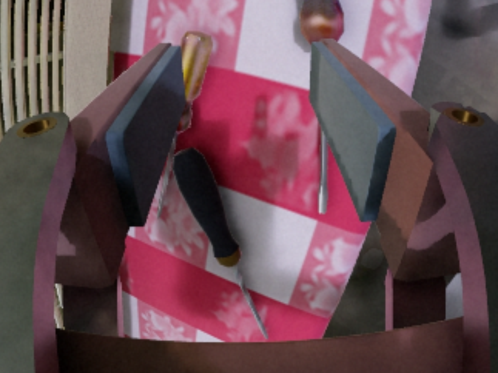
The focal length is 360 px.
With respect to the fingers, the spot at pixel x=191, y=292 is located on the left.
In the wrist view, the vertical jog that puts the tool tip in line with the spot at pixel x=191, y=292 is 277 millimeters down.
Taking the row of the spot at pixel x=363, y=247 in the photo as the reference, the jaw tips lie above it.
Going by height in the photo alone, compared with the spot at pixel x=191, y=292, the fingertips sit higher.
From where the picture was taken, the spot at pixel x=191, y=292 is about 360 millimeters away.
